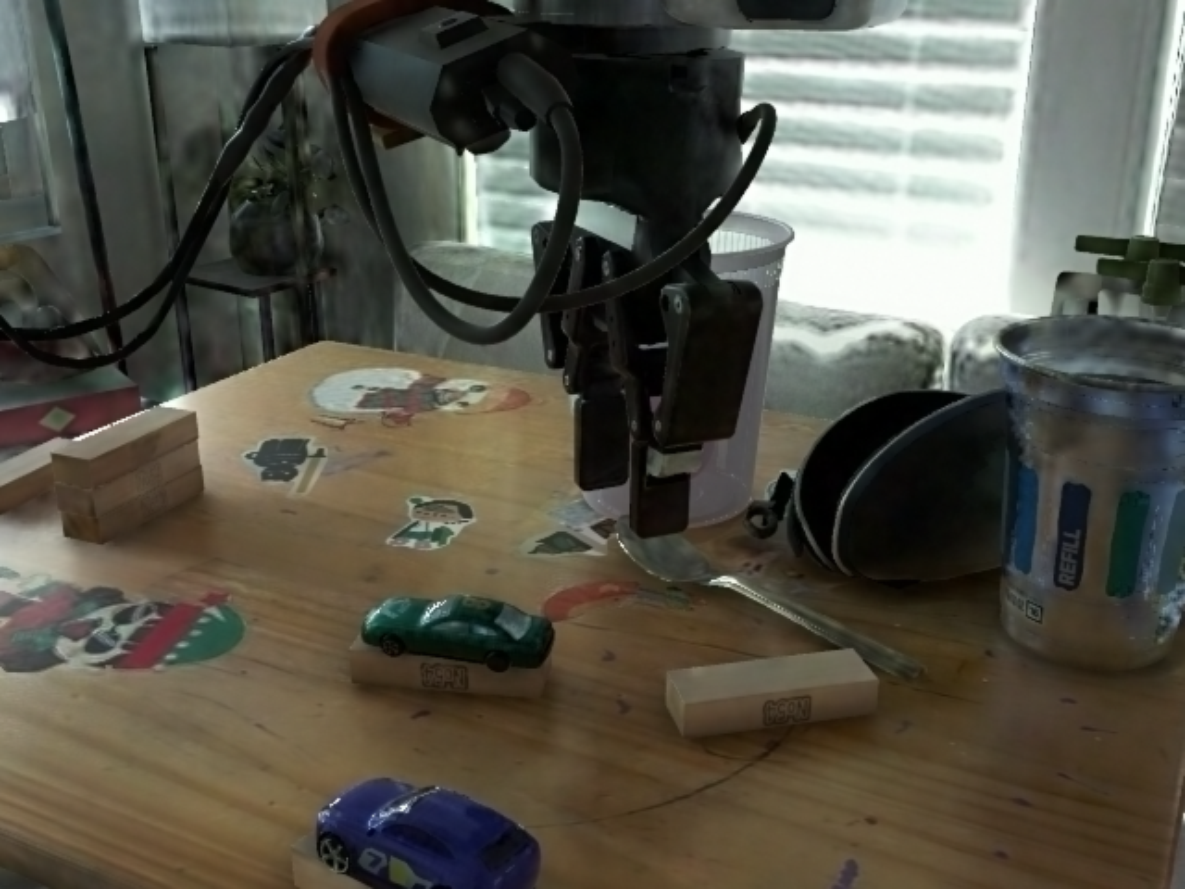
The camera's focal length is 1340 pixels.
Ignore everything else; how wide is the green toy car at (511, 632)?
About 0.025m, judging by the image.
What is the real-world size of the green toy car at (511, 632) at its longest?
0.073m, roughly.
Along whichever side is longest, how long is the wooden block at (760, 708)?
I'd put the wooden block at (760, 708) at 0.078m.
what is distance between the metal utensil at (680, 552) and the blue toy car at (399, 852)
Straight line: 0.269m.
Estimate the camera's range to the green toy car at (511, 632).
Roughly 0.500m.
